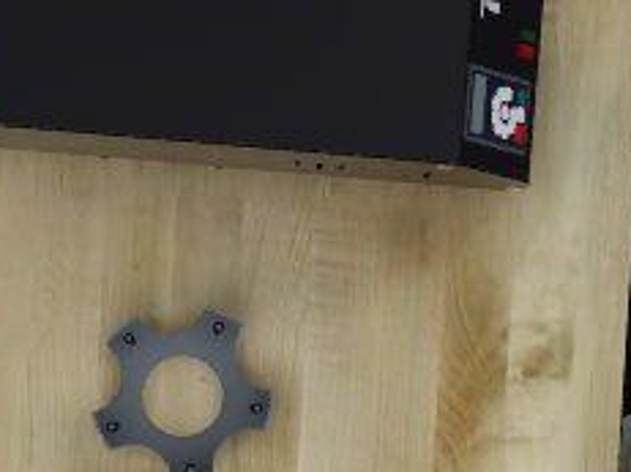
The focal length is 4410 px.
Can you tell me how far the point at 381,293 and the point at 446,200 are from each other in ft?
0.235

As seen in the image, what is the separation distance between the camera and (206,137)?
263.2 cm

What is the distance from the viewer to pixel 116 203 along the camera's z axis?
2.776 metres

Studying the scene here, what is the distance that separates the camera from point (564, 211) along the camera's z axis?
2.778 meters

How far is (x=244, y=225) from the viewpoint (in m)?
2.775

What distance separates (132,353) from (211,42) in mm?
229

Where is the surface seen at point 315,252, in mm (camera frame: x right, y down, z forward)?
(0, 10, 2774)

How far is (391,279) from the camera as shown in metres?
2.773

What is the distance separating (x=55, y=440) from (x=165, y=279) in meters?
0.122

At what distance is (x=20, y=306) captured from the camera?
277.0 cm

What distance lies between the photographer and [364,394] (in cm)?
276.7

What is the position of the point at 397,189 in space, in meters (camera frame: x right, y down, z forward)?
(0.052, -0.029, 2.778)

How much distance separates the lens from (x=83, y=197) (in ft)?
9.108

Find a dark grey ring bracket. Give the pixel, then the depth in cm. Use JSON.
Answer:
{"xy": [113, 426], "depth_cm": 273.4}

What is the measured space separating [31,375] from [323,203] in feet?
0.700
